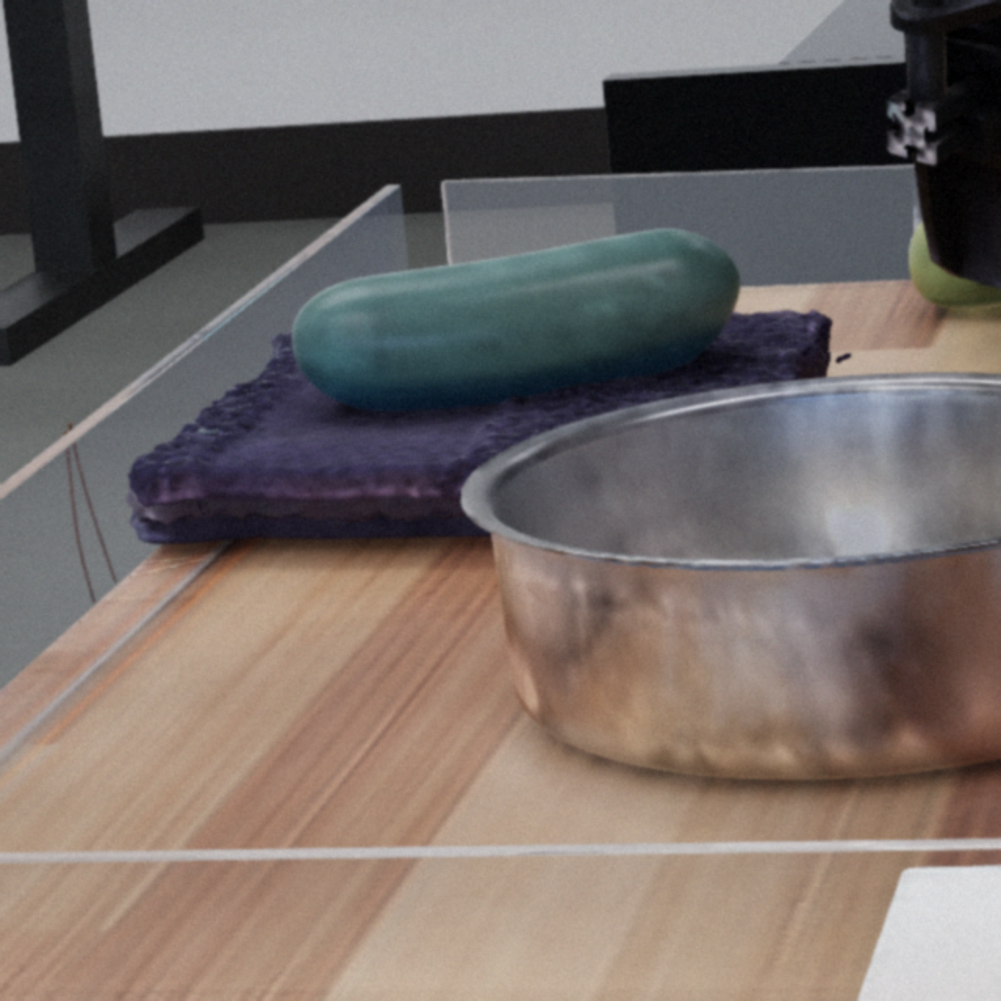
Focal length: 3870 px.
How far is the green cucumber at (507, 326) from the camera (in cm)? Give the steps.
Actual size ≈ 7.3 cm
Endpoints: (297, 361), (739, 289)
Size in the image = √((739 - 297)² + (361 - 289)²) = 448 px
Distance from the camera = focal length · actual size / size in the image = 3870 · 7.3 / 448 = 63.1 cm
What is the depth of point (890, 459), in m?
0.546
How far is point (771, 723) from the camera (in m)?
0.465
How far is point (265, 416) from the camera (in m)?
0.631
